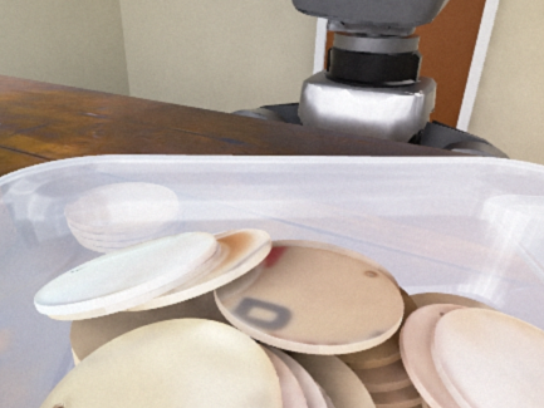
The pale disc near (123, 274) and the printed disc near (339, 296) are 0.055 m apart.
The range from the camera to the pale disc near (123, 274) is 0.107 m.
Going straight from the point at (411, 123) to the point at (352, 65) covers 0.080 m.
